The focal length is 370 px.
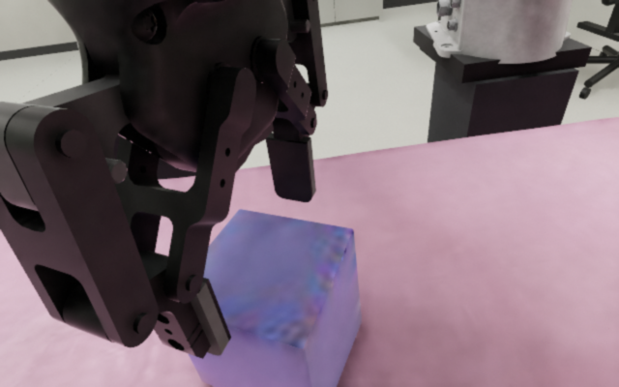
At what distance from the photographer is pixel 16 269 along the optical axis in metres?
0.297

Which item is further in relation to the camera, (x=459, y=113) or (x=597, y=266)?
(x=459, y=113)

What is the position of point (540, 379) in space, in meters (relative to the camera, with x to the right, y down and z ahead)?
(0.119, 0.096, 0.193)

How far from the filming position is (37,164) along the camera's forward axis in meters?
0.063

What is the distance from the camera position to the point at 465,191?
0.319 m

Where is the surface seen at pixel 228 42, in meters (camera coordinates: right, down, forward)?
(-0.024, -0.044, 0.109)

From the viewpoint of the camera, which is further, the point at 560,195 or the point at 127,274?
the point at 560,195

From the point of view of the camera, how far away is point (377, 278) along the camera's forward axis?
25.5 centimetres

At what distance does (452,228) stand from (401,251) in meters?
0.046

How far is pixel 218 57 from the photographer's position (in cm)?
10.5

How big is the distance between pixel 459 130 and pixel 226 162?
0.524 m

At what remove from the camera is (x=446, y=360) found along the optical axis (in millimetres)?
206

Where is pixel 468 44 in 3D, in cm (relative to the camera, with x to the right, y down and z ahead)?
(21.5, -20.1, 50.4)

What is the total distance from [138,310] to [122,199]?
0.036 m

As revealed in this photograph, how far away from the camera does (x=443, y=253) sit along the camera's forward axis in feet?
0.875

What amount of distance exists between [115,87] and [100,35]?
0.011 m

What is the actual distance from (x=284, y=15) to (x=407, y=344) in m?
0.183

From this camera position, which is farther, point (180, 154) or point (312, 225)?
point (312, 225)

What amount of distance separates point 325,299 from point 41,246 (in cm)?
10.4

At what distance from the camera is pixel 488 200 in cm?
30.6

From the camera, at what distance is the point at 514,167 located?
33.8 cm

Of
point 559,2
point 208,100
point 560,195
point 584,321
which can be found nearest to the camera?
point 208,100

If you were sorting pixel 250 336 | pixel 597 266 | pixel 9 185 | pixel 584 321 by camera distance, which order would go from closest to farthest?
pixel 9 185 < pixel 250 336 < pixel 584 321 < pixel 597 266
